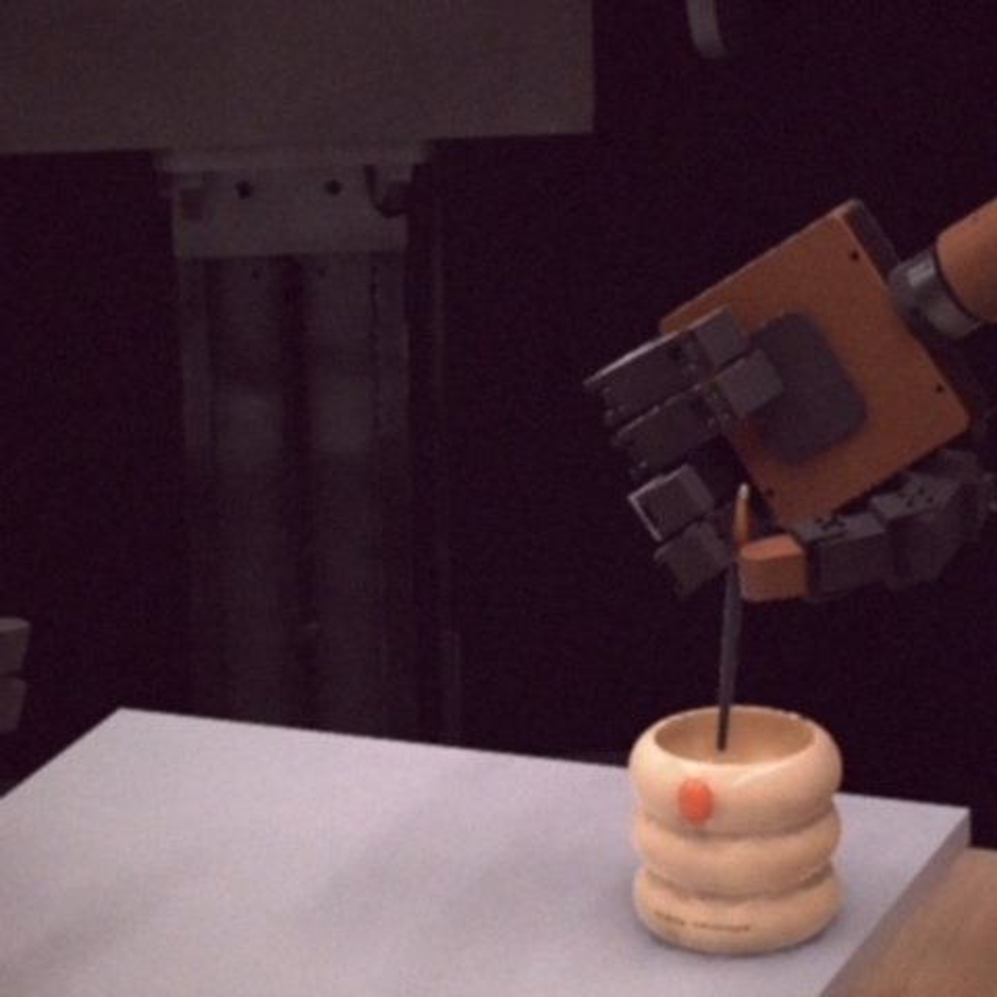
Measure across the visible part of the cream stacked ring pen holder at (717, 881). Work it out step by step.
Actual size ≈ 10.4 cm
Edge pixels: (629, 828), (841, 828)
Size in pixels = 841 − 629 = 212 px
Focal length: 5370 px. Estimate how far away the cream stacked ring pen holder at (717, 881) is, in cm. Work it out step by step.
Distance = focal length × actual size ÷ size in pixels = 5370 × 10.4 ÷ 212 = 263.4 cm
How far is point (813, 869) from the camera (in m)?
2.643
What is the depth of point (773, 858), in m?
2.623
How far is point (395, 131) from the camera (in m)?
2.993
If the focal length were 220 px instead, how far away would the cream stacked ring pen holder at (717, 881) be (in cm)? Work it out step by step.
Distance = focal length × actual size ÷ size in pixels = 220 × 10.4 ÷ 212 = 10.8 cm
